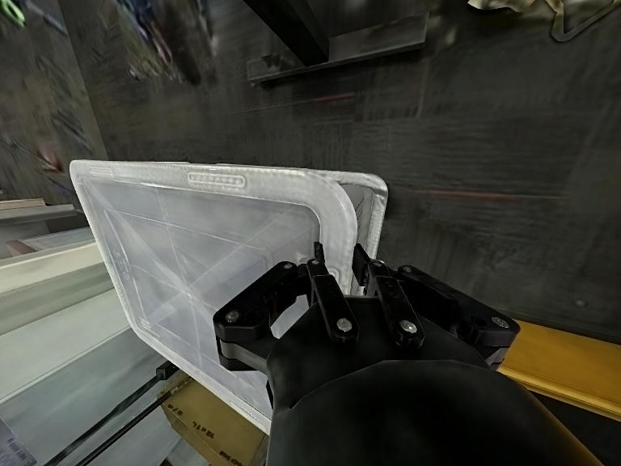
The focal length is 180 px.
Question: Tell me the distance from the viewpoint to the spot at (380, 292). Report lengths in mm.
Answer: 95 millimetres.

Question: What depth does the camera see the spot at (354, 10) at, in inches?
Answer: 23.3 inches.

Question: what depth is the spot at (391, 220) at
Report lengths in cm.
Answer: 72.9 centimetres.

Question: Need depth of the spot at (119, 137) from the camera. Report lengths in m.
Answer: 1.342 metres.

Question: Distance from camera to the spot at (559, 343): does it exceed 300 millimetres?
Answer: Yes.

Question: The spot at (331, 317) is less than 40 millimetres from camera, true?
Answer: No.

